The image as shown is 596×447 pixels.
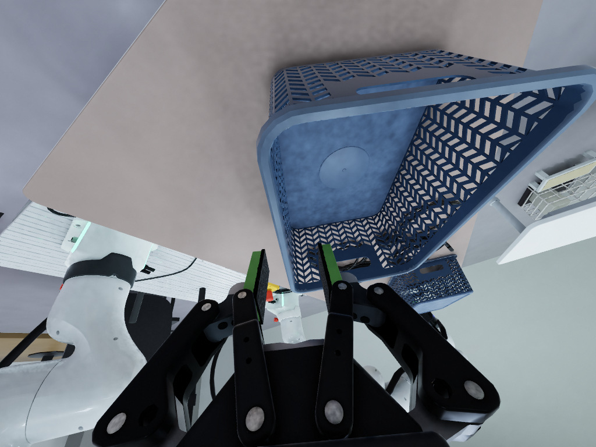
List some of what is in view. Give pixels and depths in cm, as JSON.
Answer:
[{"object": "white desk", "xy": [564, 223], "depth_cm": 101.6}, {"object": "blue plastic basket", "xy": [315, 116], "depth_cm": 10.6}]

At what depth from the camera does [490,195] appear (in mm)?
201

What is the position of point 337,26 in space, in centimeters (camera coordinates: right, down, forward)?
(3.5, -17.5, 17.8)

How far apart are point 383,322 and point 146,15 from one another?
1204 mm

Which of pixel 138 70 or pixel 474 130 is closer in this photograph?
pixel 138 70

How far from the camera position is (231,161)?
0.876 ft

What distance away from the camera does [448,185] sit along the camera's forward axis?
0.391 meters

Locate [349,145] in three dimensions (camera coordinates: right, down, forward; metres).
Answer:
(0.070, -0.107, 0.273)

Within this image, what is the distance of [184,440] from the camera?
0.214 feet

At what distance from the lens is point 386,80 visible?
0.145 meters

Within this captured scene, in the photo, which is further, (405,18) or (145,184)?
(145,184)

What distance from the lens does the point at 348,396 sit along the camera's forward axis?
67 mm

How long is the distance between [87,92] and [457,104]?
1373 mm

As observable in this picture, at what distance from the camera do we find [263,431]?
6.1 cm

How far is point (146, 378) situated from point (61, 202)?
33.6 cm

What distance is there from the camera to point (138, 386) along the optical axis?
77 mm

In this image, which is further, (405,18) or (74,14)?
(74,14)

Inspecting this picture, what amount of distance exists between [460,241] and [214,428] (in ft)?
2.575
